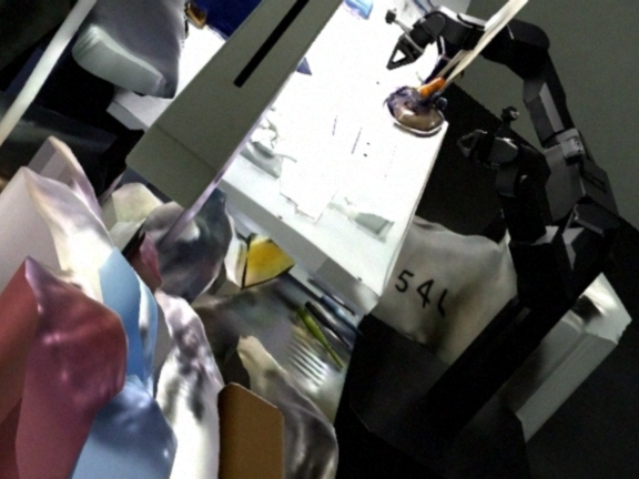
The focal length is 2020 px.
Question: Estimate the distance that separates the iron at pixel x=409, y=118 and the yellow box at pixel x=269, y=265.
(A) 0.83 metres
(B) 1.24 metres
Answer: (B) 1.24 metres

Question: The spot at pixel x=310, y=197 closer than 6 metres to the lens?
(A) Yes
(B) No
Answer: (A) Yes

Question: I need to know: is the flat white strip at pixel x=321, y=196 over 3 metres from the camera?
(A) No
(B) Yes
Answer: (B) Yes

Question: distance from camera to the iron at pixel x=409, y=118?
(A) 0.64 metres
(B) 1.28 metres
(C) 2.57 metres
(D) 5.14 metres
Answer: (D) 5.14 metres

